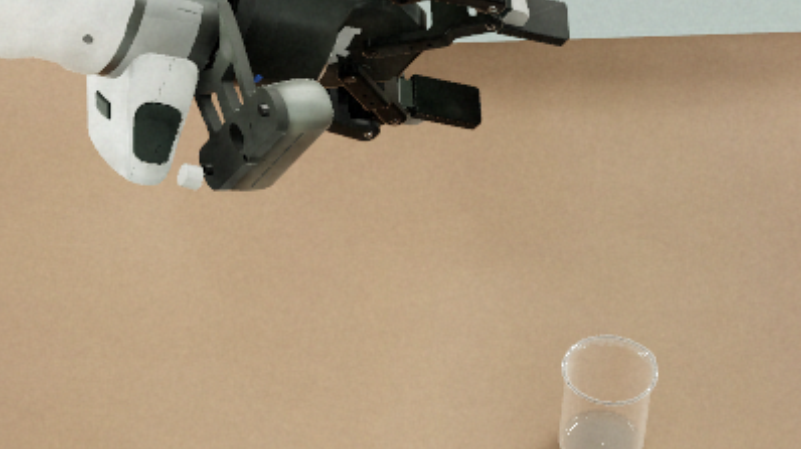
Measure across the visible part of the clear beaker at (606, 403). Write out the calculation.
True size ≈ 4.3 cm
Edges: (563, 402), (647, 405)
Apparent size = √((647 - 563)² + (405 - 402)²) = 84 px
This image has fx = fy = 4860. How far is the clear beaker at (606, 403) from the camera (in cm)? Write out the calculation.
Depth = focal length × true size / apparent size = 4860 × 4.3 / 84 = 248.8 cm
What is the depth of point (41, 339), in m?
2.56
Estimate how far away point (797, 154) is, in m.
2.71
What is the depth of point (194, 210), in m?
2.64
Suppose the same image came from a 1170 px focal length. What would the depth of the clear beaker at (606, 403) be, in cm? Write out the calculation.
Depth = focal length × true size / apparent size = 1170 × 4.3 / 84 = 59.9 cm
